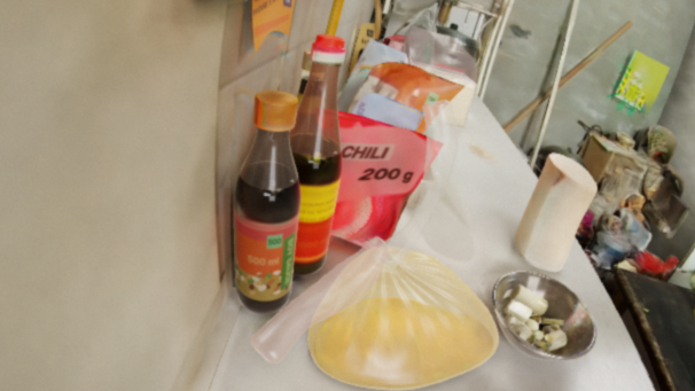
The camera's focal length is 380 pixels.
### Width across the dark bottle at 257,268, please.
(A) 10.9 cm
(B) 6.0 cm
(B)

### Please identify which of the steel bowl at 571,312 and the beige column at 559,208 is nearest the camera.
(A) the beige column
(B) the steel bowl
(B)

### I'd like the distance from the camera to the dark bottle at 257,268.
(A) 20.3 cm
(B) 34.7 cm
(B)

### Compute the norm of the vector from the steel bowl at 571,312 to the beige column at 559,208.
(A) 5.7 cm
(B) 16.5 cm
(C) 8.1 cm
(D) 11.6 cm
(B)

